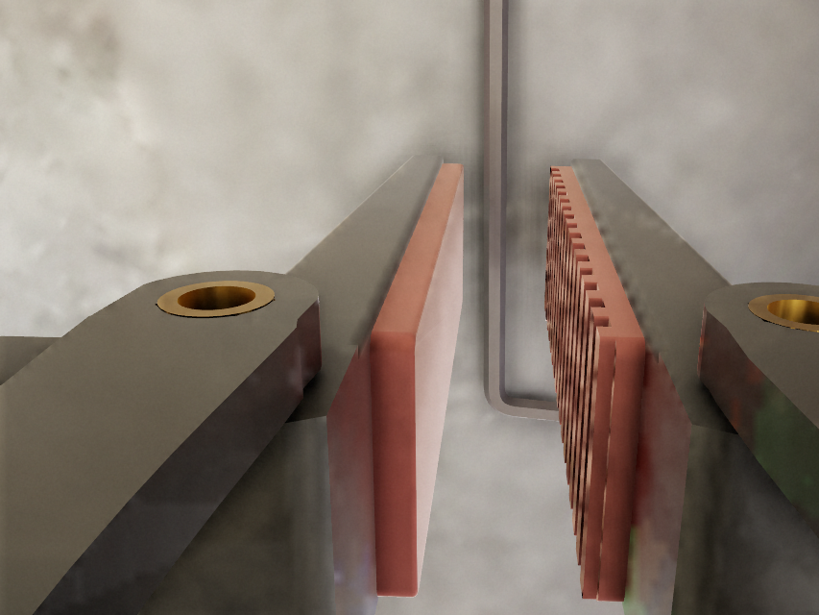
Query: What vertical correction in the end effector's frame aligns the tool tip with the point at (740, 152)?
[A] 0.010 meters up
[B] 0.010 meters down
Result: [A] 0.010 meters up
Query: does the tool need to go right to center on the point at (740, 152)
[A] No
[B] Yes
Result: [B] Yes
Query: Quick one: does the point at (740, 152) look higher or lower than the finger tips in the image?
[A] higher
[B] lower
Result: [A] higher
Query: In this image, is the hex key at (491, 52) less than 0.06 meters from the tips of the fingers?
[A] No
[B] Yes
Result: [B] Yes
